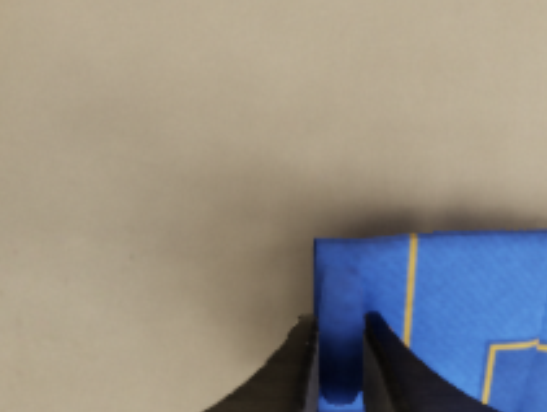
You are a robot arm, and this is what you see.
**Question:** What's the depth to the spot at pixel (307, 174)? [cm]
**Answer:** Roughly 16.9 centimeters from the viewpoint.

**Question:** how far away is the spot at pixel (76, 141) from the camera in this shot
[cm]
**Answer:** It's 18.6 centimeters away.

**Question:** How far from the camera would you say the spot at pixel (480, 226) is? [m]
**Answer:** It's roughly 0.154 meters from the lens.

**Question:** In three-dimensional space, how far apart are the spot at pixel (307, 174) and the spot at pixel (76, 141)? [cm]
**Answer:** It comes to 9.4 centimeters.

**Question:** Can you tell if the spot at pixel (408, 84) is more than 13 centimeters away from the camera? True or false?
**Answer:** True

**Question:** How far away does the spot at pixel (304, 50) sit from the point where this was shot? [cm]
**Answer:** Depth: 17.6 centimeters.

